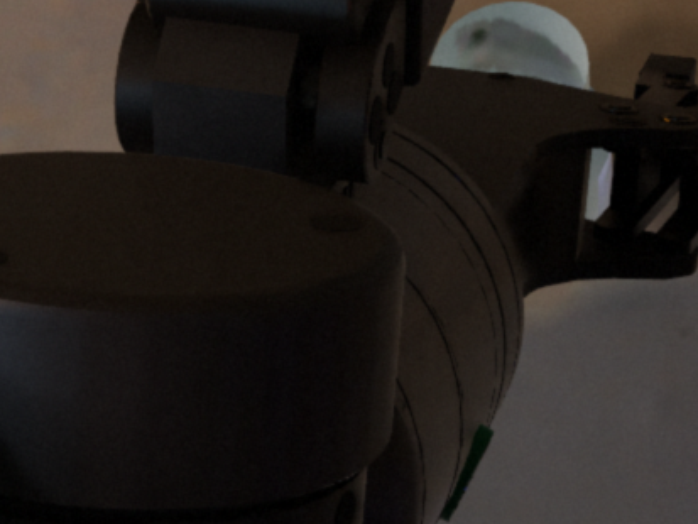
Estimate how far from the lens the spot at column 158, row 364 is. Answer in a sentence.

The spot at column 158, row 364 sits 286 millimeters from the camera.

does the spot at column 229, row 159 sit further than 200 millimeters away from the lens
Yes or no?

yes

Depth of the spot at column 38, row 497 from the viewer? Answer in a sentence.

Seen from the camera, the spot at column 38, row 497 lies at a depth of 290 millimeters.

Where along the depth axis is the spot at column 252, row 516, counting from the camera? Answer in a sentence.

The distance from the camera to the spot at column 252, row 516 is 296 millimeters.

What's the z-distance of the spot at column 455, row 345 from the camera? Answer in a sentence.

The camera depth at the spot at column 455, row 345 is 382 millimeters.

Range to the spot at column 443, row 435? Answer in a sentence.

Measured from the camera, the spot at column 443, row 435 is 370 millimeters away.

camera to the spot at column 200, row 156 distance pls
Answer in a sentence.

The camera depth at the spot at column 200, row 156 is 360 millimeters.

